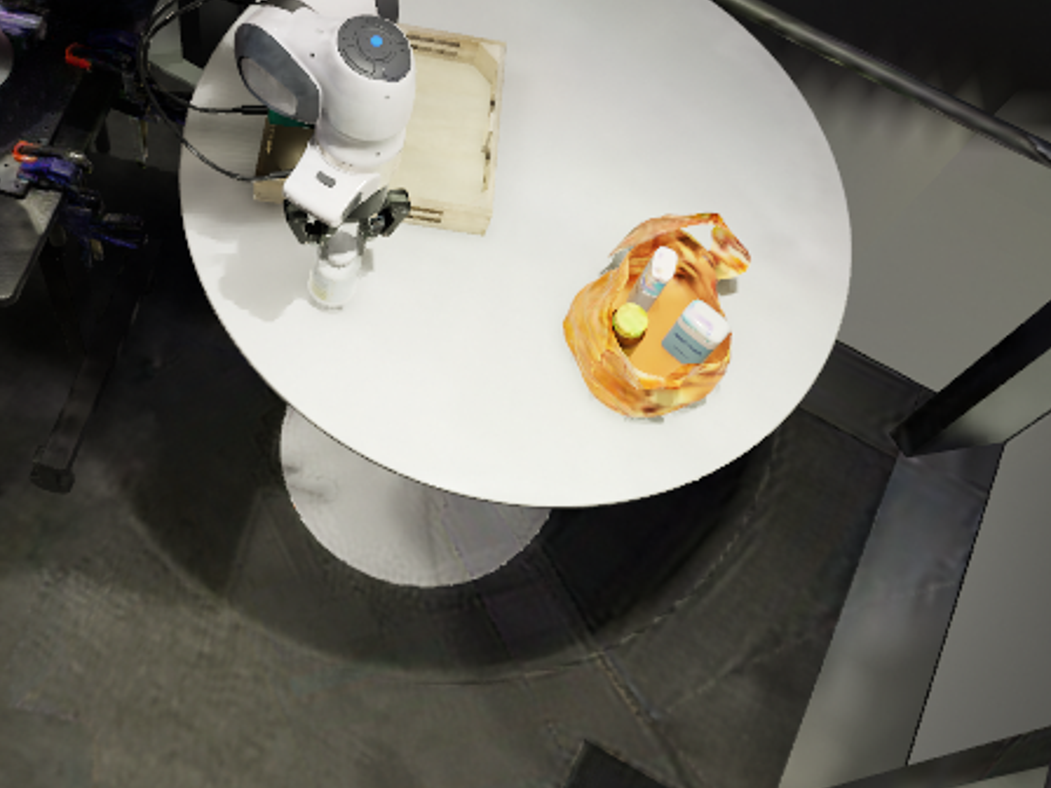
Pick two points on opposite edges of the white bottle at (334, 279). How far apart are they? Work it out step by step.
True size ≈ 5.5 cm
Edge pixels: (310, 275), (356, 283)
Apparent size = √((356 - 310)² + (283 - 275)²) = 47 px
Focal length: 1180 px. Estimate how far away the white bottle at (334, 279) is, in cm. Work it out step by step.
Depth = focal length · true size / apparent size = 1180 · 5.5 / 47 = 138.1 cm
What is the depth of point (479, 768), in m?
2.236
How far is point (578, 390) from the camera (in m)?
1.455
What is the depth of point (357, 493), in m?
2.445
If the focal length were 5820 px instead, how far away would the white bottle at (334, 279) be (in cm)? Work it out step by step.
Depth = focal length · true size / apparent size = 5820 · 5.5 / 47 = 681.1 cm
